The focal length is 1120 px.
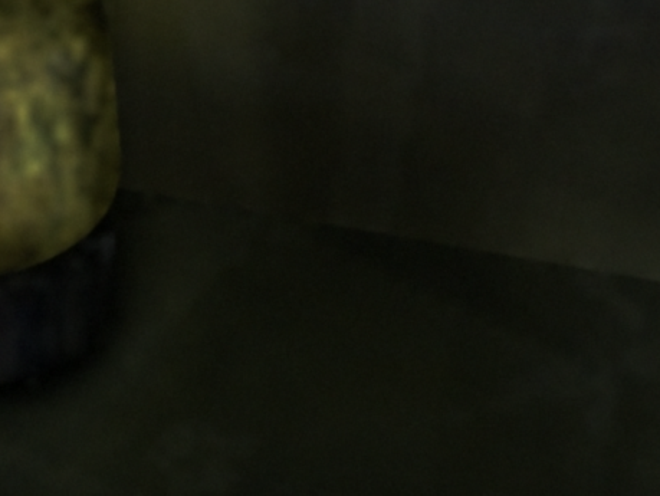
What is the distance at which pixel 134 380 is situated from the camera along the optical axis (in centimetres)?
17.3

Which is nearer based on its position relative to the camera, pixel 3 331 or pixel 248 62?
pixel 3 331

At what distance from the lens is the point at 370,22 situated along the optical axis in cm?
17.1

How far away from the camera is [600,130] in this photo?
176 mm

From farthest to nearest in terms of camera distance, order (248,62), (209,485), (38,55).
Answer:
1. (248,62)
2. (209,485)
3. (38,55)

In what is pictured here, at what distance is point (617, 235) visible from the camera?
190mm

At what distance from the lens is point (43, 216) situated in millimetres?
147

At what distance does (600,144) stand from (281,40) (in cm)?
5.3

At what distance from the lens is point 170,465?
162mm

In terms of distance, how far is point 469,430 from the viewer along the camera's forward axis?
170mm

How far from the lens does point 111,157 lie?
0.156 m

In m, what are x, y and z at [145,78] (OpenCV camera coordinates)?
(-0.031, -0.029, 0.187)

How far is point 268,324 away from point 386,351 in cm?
2.0

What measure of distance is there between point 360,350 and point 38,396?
5.1cm

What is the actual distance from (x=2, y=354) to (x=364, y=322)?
0.191 feet

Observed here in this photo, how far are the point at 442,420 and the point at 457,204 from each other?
0.040m

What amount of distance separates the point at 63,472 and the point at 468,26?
0.089m

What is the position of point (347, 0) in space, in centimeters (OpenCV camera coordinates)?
(0.3, -3.8, 17.0)

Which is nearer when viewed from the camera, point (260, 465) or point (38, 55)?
point (38, 55)

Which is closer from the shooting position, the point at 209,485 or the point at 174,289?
the point at 209,485

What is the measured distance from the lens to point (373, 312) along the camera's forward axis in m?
0.186

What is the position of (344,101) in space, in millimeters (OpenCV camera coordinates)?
(2, -24, 182)

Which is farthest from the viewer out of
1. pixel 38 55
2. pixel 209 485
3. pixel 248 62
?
pixel 248 62
